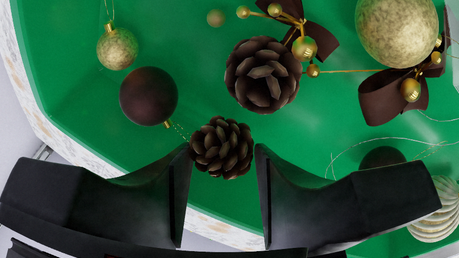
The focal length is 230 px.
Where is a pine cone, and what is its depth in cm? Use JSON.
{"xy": [220, 136], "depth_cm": 12.0}
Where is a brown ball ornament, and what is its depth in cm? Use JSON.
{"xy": [158, 102], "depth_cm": 12.8}
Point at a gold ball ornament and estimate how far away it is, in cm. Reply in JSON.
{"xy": [409, 24], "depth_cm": 5.3}
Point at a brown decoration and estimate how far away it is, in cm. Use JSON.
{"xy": [263, 87], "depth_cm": 9.9}
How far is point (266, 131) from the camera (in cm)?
16.0
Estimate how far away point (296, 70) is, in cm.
9.3
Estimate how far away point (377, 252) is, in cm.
15.9
